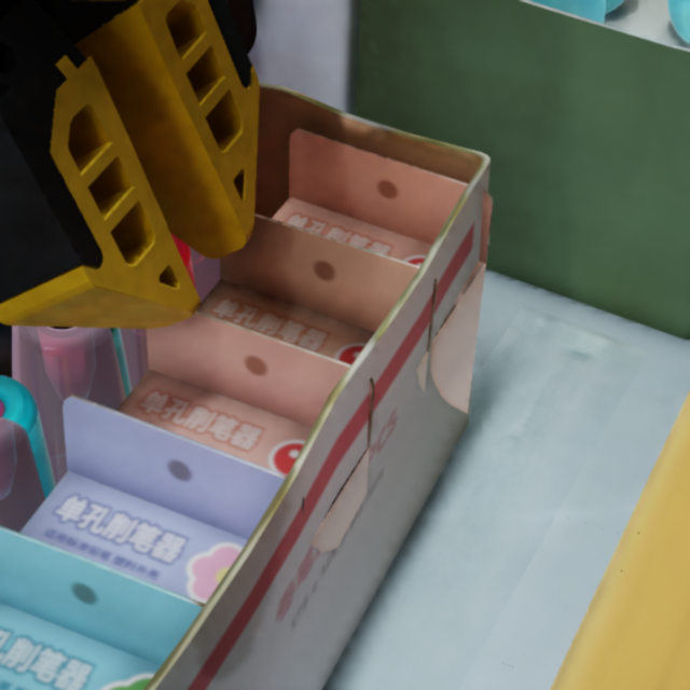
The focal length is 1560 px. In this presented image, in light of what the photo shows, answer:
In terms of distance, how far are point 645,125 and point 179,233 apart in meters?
0.139

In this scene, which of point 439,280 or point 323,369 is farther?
point 439,280

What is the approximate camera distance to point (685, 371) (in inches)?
17.83

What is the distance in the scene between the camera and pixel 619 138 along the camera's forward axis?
424 millimetres

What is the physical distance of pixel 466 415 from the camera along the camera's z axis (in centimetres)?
42.7

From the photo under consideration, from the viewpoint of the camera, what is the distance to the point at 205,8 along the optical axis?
1.066ft

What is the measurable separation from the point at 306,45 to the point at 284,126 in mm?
74

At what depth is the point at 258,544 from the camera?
28.8 centimetres

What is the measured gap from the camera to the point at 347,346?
0.367 meters

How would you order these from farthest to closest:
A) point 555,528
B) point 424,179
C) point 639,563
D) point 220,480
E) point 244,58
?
1. point 555,528
2. point 424,179
3. point 244,58
4. point 220,480
5. point 639,563

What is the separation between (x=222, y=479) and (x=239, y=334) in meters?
0.037

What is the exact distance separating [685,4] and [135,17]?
0.293 m

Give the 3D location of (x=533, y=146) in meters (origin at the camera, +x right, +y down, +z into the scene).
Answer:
(0.053, -0.056, 0.441)

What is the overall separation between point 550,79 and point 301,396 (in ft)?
0.434

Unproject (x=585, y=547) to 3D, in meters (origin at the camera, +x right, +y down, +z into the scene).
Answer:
(0.062, 0.052, 0.404)

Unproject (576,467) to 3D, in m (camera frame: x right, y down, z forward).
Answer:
(0.063, 0.033, 0.424)

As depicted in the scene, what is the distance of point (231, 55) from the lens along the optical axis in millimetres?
333

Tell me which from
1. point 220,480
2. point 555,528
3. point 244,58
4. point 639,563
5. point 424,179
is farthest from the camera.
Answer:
point 555,528

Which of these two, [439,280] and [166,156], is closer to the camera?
[166,156]

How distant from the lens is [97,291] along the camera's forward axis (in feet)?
0.996

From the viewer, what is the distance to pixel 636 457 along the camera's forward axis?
1.403 feet

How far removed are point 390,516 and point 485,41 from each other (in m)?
0.134
